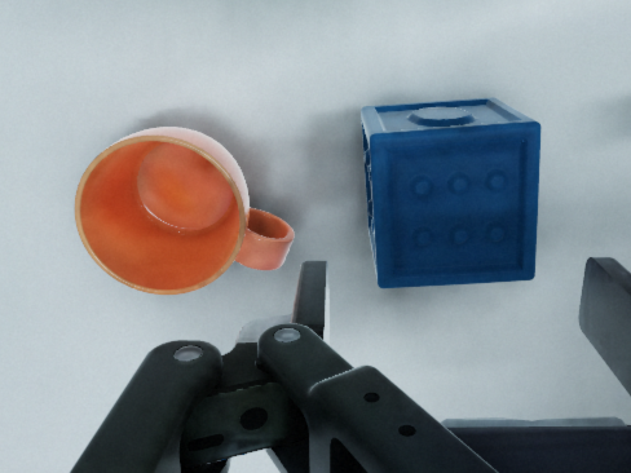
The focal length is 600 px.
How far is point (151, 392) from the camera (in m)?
0.100
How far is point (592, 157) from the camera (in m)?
0.246
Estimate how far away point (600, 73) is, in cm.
23.5
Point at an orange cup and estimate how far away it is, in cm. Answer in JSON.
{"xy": [168, 178], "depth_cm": 24.2}
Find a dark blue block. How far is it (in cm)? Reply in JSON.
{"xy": [475, 172], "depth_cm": 19.3}
